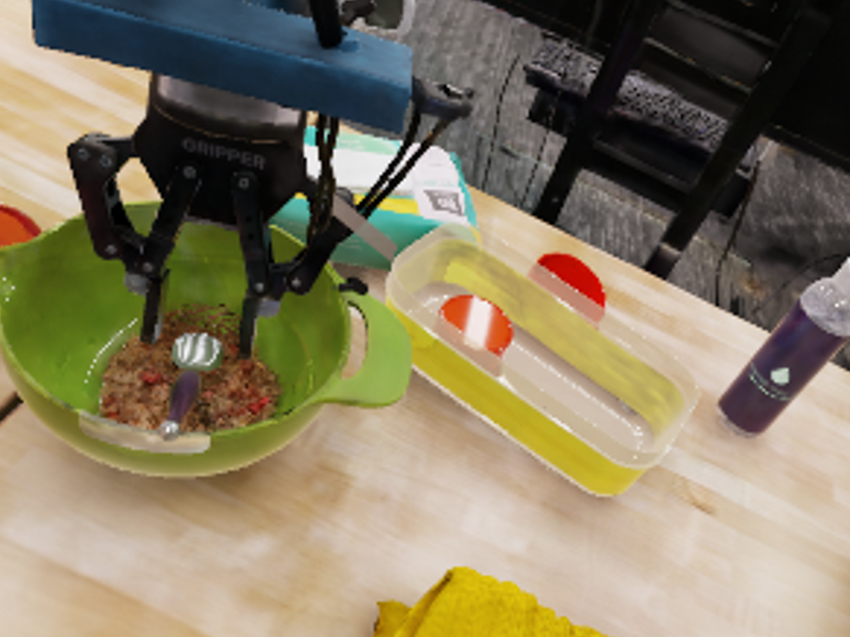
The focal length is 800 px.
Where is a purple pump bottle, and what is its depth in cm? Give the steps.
Pixel: (804, 331)
Edge pixels: (794, 306), (839, 350)
Apparent size = √((839 - 794)² + (350 - 306)²) = 63 px
Actual size ≈ 4.6 cm
Depth = focal length × actual size / apparent size = 800 × 4.6 / 63 = 58.4 cm
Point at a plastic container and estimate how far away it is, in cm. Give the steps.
Pixel: (635, 407)
Edge pixels: (484, 423), (576, 289)
Apparent size = √((576 - 484)² + (423 - 289)²) = 163 px
Actual size ≈ 12.8 cm
Depth = focal length × actual size / apparent size = 800 × 12.8 / 163 = 62.8 cm
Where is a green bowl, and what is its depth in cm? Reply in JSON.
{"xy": [59, 360], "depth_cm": 48.0}
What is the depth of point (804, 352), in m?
0.598
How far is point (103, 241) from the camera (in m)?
0.400
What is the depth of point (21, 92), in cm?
66.5
